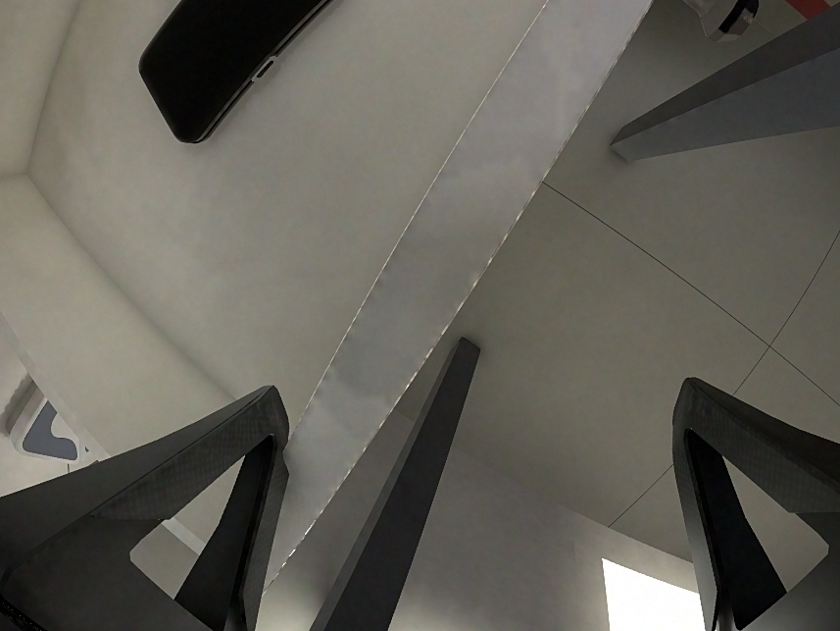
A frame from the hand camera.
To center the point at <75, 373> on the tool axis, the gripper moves 187 mm to the left and 39 mm down.
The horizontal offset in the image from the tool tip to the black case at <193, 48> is 126 mm to the left.
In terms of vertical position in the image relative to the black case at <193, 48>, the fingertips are further down.
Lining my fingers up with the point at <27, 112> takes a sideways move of 321 mm to the left.
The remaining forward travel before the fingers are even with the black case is 106 mm.
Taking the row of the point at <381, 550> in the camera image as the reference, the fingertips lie above it.
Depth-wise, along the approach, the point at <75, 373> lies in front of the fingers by 34 mm.
